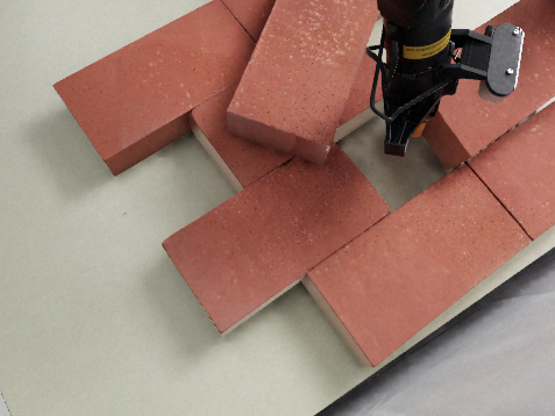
Give me the range from the camera to the red brick located at x=298, y=54.
A. 30.9 inches
B. 21.1 inches
B
What's the distance to the surface at x=307, y=389 from the camera position?
A. 20.3 inches
B. 4.5 inches
C. 9.6 inches
A
Need to know the nearer one: the surface at x=351, y=115 or the surface at x=203, y=286.
A. the surface at x=203, y=286
B. the surface at x=351, y=115
A
Please report the distance between the lens and the surface at x=183, y=349.
A. 20.6 inches
B. 12.8 inches
A
Could you estimate how far the surface at x=71, y=179 is from the camera?
A. 22.7 inches
B. 45.8 inches
A
At what distance from the camera does the surface at x=78, y=4 appear?
A. 12.5 inches
B. 25.9 inches
B
Checking: how far is the surface at x=218, y=230 from my camera right now?
A. 9.4 inches
B. 20.3 inches
C. 4.3 inches
D. 2.0 inches
B
Can you measure the red brick located at x=298, y=54 to the surface at x=203, y=286?
A. 11.1 inches
B. 23.5 inches
C. 5.2 inches
A
